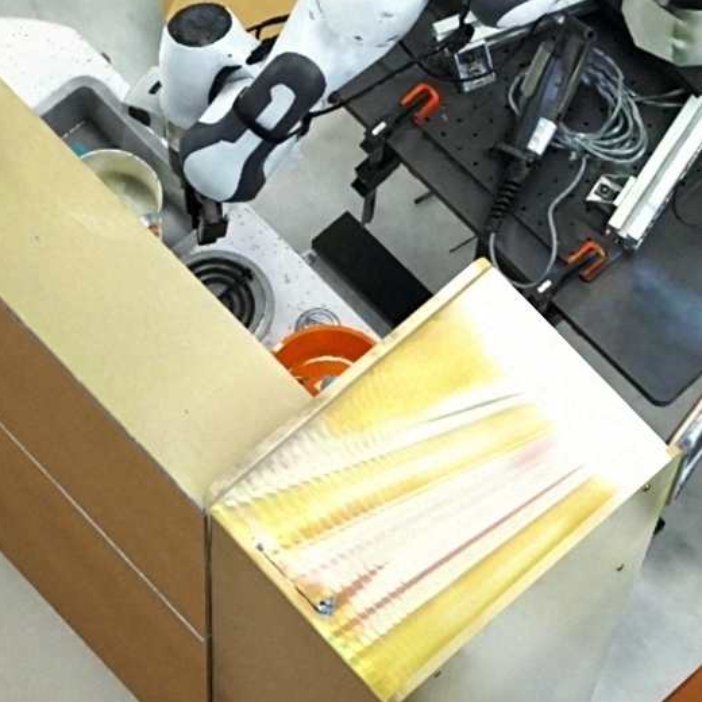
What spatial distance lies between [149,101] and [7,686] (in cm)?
94.1

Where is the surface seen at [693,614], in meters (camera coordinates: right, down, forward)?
(0.438, 0.337, 4.272)

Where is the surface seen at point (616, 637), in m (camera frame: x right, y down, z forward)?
(0.338, 0.365, 4.258)

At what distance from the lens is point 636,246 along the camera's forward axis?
365.5 cm

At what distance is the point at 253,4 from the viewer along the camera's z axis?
437.7 cm

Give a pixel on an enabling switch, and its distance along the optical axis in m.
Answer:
(562, 60), 3.686 m

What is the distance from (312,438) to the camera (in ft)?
10.73

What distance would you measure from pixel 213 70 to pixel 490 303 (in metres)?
0.41

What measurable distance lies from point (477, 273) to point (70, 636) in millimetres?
1122

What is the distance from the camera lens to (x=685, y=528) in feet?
14.16

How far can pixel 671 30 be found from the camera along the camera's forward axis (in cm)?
365.1

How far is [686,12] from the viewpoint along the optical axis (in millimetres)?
3615

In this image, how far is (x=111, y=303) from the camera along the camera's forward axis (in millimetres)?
3338

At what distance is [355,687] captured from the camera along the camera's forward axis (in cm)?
326.7

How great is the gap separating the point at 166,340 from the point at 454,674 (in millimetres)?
436
